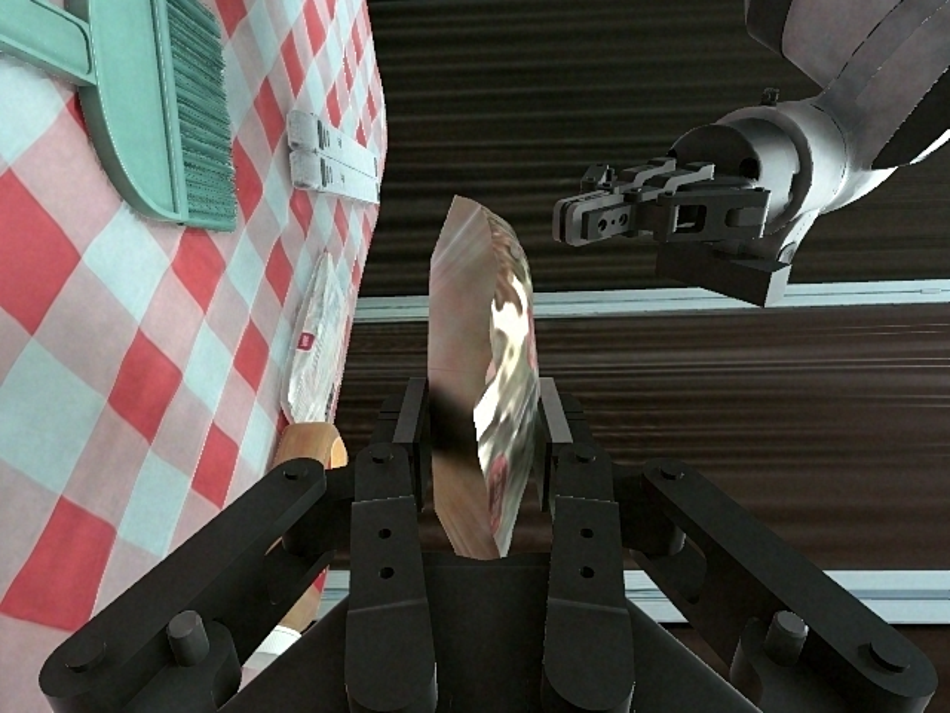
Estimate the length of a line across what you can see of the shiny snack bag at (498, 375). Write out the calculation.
Actual size ≈ 3.0 cm
Edges: (429, 379), (538, 374)
Apparent size = √((538 − 429)² + (379 − 374)²) = 109 px
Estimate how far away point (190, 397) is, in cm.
29.0
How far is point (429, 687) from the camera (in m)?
0.071
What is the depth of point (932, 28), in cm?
31.9
